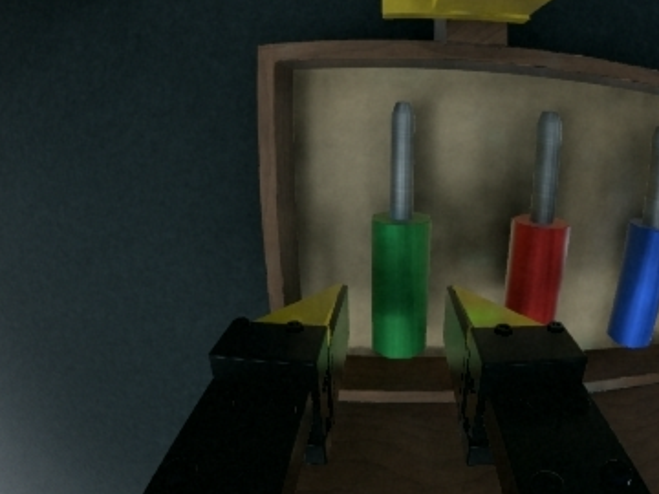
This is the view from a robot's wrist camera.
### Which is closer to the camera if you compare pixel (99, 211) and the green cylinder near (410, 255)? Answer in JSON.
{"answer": "green cylinder near (410, 255)"}

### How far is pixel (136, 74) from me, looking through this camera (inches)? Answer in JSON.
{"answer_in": 5.3}

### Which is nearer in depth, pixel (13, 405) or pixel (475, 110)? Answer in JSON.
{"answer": "pixel (475, 110)"}

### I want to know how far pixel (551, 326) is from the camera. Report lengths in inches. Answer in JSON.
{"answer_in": 2.9}

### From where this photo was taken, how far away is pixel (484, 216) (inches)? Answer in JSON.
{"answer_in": 5.0}

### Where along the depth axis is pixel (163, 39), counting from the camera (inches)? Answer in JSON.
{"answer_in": 5.1}

